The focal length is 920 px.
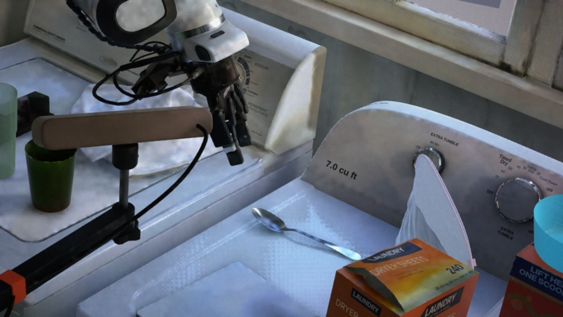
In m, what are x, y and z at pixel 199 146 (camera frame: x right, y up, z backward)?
(-0.144, 0.022, -1.609)

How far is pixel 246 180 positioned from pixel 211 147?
84mm

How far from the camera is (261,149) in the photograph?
1.667m

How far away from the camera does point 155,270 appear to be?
4.399ft

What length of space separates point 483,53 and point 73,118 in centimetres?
101.7

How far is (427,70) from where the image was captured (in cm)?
173.7

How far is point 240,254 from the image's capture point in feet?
4.603

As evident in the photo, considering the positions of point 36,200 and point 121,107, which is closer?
point 36,200

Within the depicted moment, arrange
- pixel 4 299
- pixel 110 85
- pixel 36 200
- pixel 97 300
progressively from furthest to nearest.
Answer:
1. pixel 110 85
2. pixel 36 200
3. pixel 97 300
4. pixel 4 299

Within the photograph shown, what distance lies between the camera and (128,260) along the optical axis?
1423mm

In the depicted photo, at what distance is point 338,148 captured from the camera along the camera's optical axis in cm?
157.5

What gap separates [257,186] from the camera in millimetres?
1646

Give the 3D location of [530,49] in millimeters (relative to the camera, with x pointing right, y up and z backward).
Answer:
(445, 194, -1640)

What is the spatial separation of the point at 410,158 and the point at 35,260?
78.9 centimetres

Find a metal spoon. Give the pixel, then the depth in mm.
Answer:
(265, 218), 1477 mm

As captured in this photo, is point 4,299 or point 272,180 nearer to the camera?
point 4,299

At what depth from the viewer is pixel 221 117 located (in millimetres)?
1348

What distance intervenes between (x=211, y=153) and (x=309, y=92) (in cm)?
21.5
